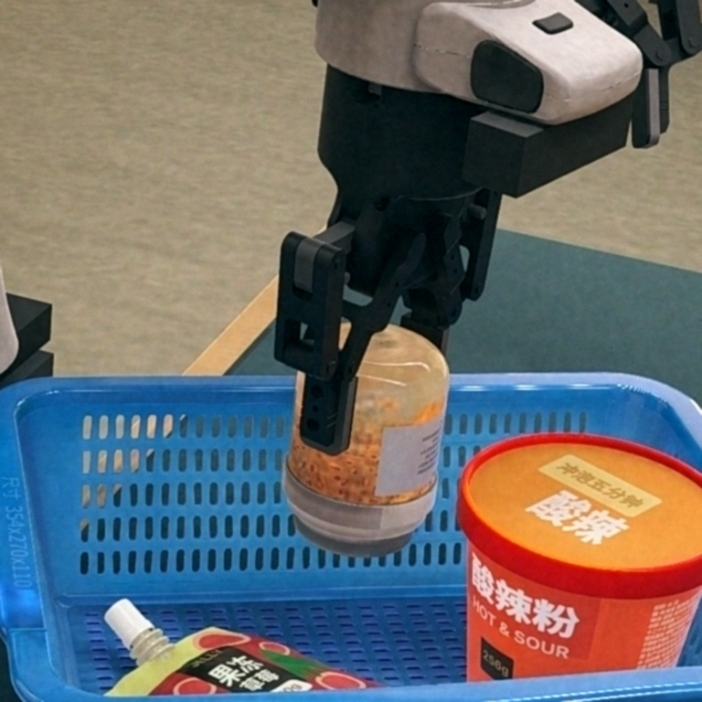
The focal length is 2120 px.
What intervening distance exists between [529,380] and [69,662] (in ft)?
0.861

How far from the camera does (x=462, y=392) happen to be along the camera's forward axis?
40.59 inches

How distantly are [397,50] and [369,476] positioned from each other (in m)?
0.195

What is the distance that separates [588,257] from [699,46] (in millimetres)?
412

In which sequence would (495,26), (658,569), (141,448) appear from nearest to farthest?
(495,26)
(658,569)
(141,448)

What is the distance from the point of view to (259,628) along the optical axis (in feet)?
3.291

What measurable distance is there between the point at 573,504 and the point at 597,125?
169mm

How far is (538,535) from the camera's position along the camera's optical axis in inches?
34.94

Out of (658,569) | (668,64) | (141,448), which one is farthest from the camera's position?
(668,64)

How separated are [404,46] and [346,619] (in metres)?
0.316

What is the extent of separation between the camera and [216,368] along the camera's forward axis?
1270 millimetres

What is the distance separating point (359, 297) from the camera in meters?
1.370

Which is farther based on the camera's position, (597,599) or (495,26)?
(597,599)

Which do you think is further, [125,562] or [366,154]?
[125,562]

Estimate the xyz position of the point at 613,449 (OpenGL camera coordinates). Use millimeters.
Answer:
(119, -45, -964)

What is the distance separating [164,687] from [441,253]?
221 mm

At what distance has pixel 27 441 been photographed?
97.7cm

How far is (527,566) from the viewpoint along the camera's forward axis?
2.858 ft

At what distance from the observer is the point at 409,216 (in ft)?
2.906

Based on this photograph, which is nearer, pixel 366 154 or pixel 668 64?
pixel 366 154

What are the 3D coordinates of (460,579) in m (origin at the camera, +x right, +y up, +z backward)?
(0.054, -0.113, -1.055)

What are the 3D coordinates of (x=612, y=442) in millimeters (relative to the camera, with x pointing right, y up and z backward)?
(119, -42, -963)

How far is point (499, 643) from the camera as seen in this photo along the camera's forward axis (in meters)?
0.908
